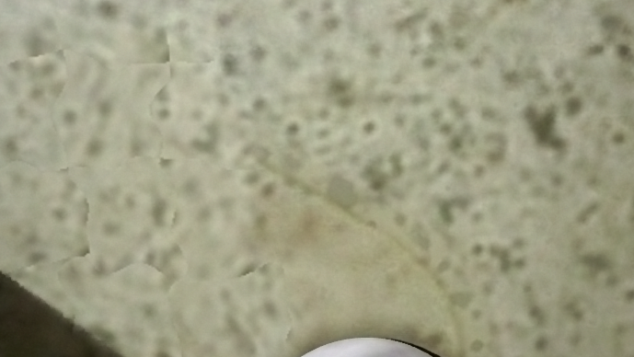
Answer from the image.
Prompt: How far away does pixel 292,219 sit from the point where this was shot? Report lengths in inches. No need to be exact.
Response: The camera is 13 inches from pixel 292,219.

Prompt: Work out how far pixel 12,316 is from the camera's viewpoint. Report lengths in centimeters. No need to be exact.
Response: Estimated at 34 centimeters.

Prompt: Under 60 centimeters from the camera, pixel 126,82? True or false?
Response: true

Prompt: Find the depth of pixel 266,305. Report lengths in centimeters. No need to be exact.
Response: The depth is 34 centimeters.

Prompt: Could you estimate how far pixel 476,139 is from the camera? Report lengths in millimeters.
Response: Approximately 329 millimeters.

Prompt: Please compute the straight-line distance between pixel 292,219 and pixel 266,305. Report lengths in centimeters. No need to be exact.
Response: About 3 centimeters.

